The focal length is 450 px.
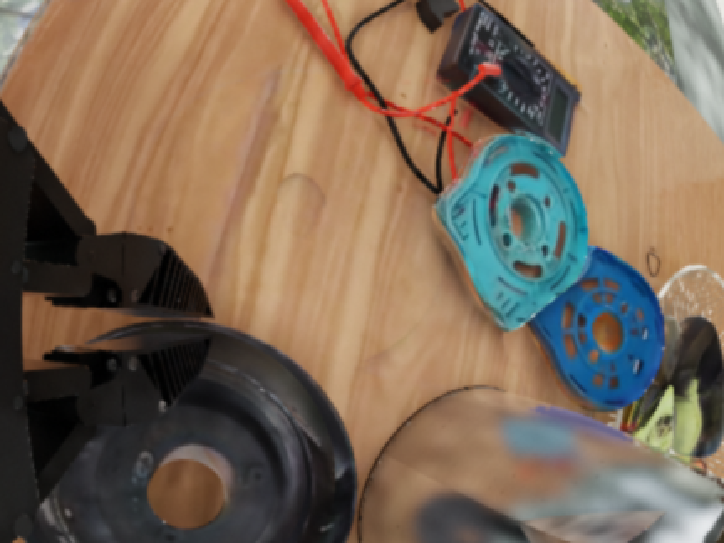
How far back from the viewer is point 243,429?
0.19m

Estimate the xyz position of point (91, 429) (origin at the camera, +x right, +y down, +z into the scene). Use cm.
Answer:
(-7.2, 4.2, 10.1)

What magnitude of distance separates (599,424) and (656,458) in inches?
1.72

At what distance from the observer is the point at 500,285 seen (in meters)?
0.28

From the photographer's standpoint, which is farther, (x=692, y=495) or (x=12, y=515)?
(x=692, y=495)

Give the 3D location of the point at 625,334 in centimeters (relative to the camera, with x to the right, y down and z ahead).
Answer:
(20.6, 5.0, 31.2)

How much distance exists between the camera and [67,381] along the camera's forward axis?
9.2cm

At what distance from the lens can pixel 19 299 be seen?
0.07 m

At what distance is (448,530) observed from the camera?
0.18 meters

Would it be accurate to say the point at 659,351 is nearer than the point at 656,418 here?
Yes

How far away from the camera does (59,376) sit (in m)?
0.09

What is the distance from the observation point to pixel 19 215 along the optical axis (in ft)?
0.22

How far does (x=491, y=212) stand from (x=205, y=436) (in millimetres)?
209

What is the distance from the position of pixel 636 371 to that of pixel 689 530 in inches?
8.49

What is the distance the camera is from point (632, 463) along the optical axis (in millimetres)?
158

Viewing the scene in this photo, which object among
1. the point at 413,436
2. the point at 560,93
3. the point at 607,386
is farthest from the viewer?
the point at 560,93

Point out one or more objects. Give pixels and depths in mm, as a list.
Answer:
- turquoise plastic cover (513, 213): 298 mm
- small dark angular block (428, 12): 280 mm

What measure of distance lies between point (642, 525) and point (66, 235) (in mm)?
202
